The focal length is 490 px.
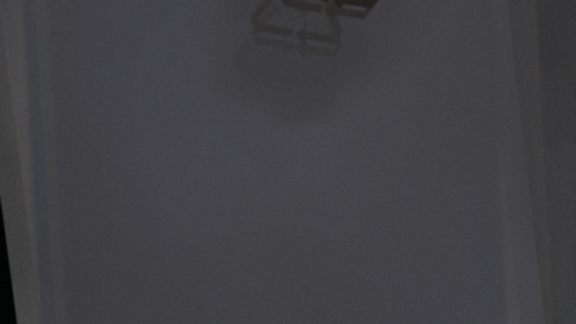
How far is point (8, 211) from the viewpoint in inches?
4.44

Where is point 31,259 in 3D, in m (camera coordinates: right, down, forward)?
(-0.059, 0.022, 0.111)

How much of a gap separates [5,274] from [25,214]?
0.02 m

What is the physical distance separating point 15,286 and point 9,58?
5.3 cm

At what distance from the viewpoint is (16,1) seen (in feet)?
0.36

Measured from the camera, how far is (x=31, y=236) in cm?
11.1

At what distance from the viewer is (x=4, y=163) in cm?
11.2

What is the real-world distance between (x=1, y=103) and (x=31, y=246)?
34 millimetres

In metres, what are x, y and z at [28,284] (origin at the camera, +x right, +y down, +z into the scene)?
(-0.060, 0.028, 0.112)

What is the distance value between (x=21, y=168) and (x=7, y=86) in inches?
0.74

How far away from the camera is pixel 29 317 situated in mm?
112

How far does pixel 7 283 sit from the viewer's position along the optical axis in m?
0.12

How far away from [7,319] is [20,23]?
71 millimetres

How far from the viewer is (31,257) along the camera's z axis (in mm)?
111

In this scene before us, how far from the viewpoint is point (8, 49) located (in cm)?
11.0

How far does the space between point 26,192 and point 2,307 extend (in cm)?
3.1

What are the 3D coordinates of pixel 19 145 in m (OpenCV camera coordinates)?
(-0.061, -0.004, 0.111)

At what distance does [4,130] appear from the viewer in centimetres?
11.2
